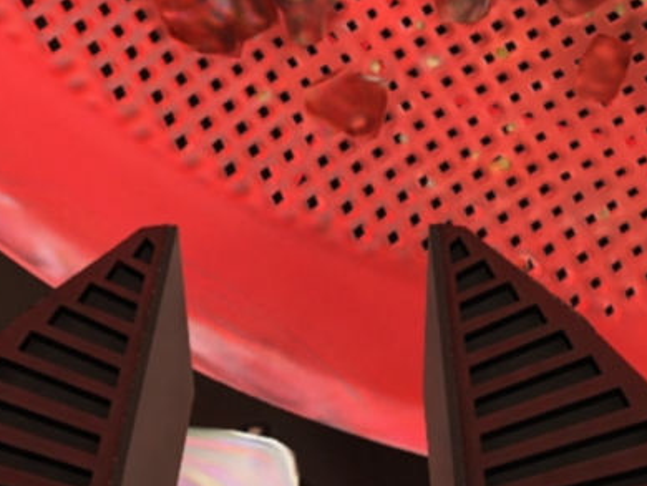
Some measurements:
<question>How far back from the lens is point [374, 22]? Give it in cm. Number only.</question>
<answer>30.1</answer>
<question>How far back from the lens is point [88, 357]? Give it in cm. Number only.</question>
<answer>13.4</answer>
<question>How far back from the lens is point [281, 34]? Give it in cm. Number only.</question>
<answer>30.7</answer>
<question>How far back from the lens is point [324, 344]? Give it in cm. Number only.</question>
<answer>28.1</answer>
